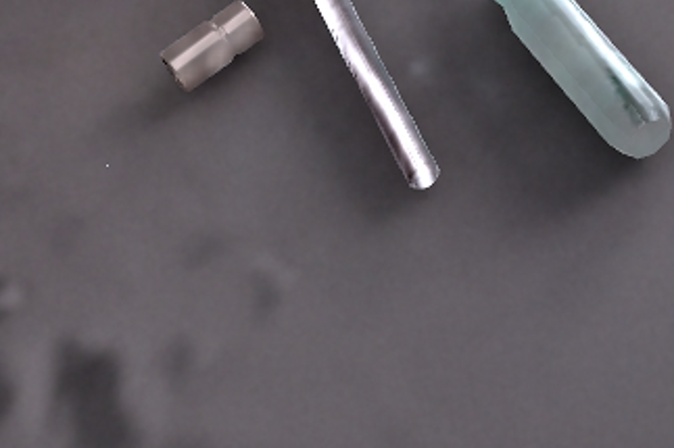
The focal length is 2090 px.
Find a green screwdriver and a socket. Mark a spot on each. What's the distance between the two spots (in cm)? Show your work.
Green screwdriver: at (568, 63), depth ~ 48.7 cm
Socket: at (186, 59), depth ~ 52.7 cm
Difference across the image ~ 9.3 cm
Depth difference = 52.7 - 48.7 = 4.0 cm
Distance = sqrt(difference across the image**2 + depth difference**2) = sqrt(9.3**2 + 4.0**2) = 10.1 cm
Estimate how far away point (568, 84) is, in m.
0.49
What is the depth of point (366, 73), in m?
0.51
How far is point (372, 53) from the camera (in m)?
0.51
